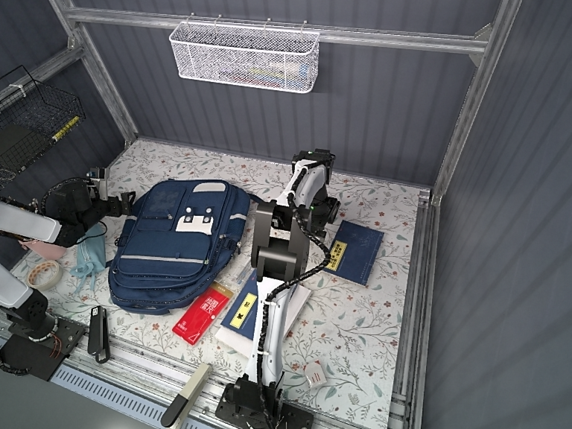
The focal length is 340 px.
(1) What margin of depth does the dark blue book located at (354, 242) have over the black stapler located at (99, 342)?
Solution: By about 16.1 centimeters.
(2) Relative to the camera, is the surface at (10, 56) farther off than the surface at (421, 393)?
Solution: Yes
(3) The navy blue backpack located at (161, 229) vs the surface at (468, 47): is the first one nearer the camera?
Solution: No
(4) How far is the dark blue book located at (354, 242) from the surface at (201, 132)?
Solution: It comes to 72.8 centimeters.
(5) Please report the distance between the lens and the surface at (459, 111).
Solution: I'd say 89.9 centimeters.
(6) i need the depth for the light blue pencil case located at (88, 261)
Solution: Estimated at 96.3 centimeters.
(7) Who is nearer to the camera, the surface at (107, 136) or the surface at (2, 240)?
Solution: The surface at (2, 240) is closer to the camera.
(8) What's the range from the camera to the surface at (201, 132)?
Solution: I'd say 130.2 centimeters.
